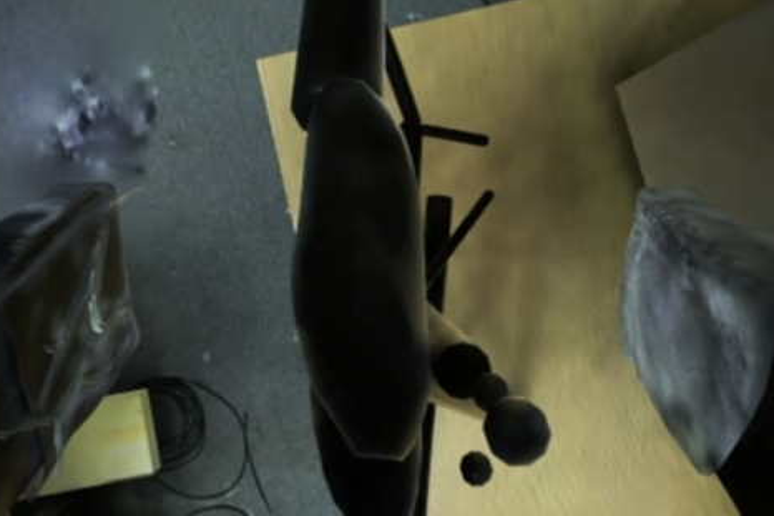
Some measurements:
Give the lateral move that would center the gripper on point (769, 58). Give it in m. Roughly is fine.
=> right: 0.10
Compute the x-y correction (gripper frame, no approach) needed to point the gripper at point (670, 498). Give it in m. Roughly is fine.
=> right: 0.14, then down: 0.20
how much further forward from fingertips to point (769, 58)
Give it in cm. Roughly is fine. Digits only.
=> 8
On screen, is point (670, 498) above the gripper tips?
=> no
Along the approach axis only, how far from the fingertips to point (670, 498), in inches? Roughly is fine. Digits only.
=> 6
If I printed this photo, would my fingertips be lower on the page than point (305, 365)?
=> no
